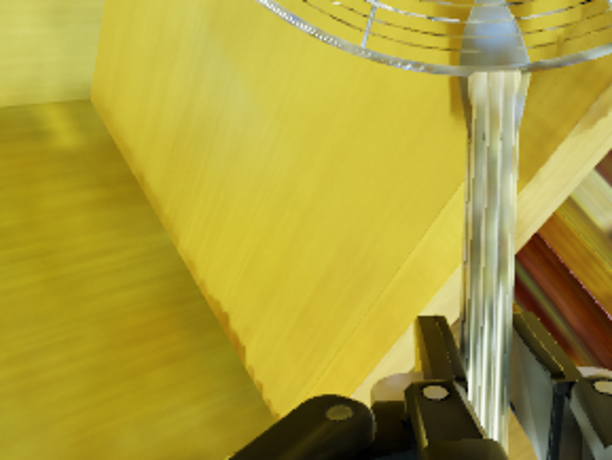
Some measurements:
In the real scene, the spot at (225, 319) and the wire strainer at pixel (488, 183) are separated by 0.279 m, point to point.
From the lens, the spot at (418, 422) is about 0.109 m away.
Between the spot at (583, 90) and the wire strainer at pixel (488, 183), the one that comes first in depth is the wire strainer at pixel (488, 183).
As for the spot at (466, 346) and the spot at (7, 441), the farther away is the spot at (7, 441).
The nearer to the camera, of the spot at (528, 359) and the spot at (225, 319), is the spot at (528, 359).
The estimated depth of the spot at (198, 132) from the camera is 0.371 m.
